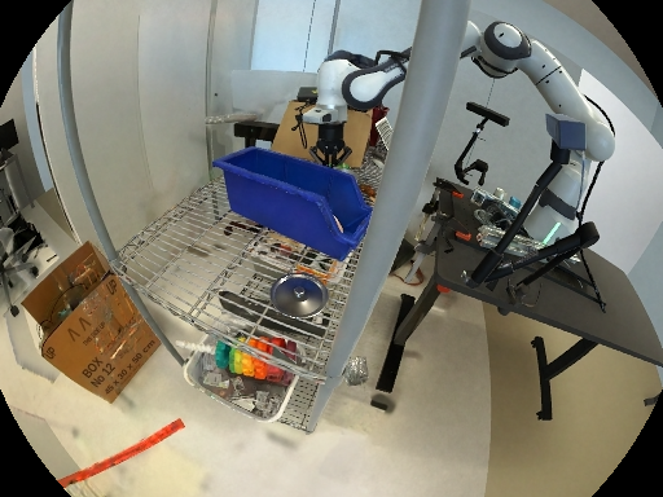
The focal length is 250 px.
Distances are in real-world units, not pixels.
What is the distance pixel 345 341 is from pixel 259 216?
0.38 metres

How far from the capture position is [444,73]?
0.09m

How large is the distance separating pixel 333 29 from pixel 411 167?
57.57 inches

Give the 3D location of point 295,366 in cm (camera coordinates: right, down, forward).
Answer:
(-4.9, 16.3, 31.2)

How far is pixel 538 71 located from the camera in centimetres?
34.3

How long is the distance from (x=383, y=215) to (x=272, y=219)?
402 millimetres

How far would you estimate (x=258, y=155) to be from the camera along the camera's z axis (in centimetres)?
57.9

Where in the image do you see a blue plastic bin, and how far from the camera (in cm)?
[299,215], 46.5 cm

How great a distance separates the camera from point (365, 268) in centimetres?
17.1

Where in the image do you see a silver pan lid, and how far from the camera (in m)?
(284, 294), 0.405 m

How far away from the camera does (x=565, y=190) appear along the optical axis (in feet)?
1.41

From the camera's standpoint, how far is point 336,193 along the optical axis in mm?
537

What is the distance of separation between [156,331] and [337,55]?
1394 mm

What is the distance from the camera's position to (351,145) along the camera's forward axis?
34.39 inches

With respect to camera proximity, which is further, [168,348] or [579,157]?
[168,348]

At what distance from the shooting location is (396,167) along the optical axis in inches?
4.88

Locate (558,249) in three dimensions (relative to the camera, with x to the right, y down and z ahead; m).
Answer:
(0.333, 0.001, 0.255)

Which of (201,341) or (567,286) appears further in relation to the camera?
(201,341)

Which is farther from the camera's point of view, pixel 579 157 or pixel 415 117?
pixel 579 157
